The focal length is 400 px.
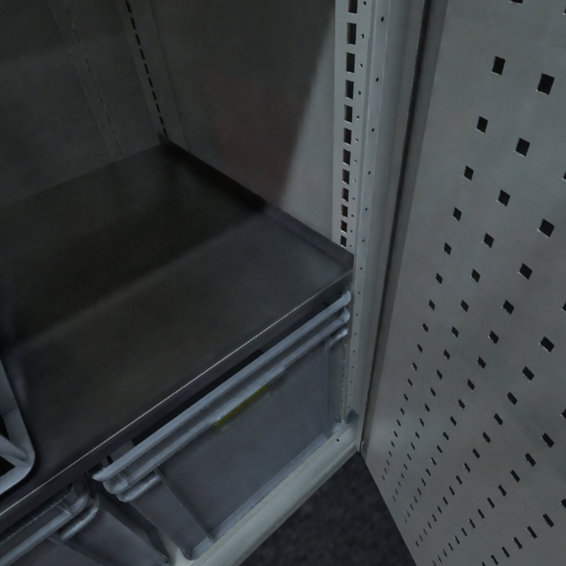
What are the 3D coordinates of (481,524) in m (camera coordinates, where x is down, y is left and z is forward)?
(0.273, -0.223, 0.453)

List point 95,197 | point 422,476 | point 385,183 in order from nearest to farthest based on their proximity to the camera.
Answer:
1. point 385,183
2. point 422,476
3. point 95,197

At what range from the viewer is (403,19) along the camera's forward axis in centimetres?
34.6

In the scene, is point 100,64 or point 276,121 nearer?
point 276,121

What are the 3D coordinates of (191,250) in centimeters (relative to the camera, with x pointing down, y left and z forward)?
(-5.0, 14.2, 61.4)

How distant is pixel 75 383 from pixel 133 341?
78mm

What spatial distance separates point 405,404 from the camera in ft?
1.829

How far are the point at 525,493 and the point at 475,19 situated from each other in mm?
383

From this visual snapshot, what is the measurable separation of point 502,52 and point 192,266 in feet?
1.476

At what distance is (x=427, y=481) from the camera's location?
0.563m

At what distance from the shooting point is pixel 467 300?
356mm

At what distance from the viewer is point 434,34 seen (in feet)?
1.053

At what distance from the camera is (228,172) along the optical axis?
0.792 meters

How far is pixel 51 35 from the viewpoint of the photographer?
692 mm

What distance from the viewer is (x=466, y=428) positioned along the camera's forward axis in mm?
421

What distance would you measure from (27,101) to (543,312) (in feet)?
2.803

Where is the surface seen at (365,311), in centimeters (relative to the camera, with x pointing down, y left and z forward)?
(4.4, -12.8, 62.7)

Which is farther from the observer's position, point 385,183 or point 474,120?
point 385,183

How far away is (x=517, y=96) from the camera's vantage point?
24.8 cm

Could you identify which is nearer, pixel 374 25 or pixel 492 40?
pixel 492 40

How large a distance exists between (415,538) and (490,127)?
0.690 metres

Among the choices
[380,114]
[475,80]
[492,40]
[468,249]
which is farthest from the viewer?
[380,114]

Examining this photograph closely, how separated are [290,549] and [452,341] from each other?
25.17 inches
